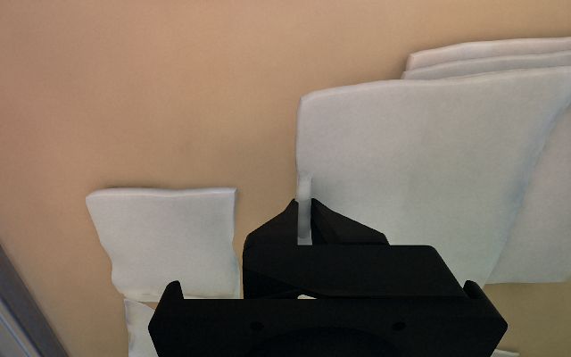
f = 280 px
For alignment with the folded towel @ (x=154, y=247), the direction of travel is left.
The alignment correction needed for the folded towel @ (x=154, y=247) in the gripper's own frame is 15.4 centimeters to the left and 10.7 centimeters down.
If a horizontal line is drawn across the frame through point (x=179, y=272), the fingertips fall above it.
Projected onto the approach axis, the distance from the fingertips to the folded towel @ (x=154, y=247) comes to 8.0 centimeters.
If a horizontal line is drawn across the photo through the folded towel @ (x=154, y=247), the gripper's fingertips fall above it.
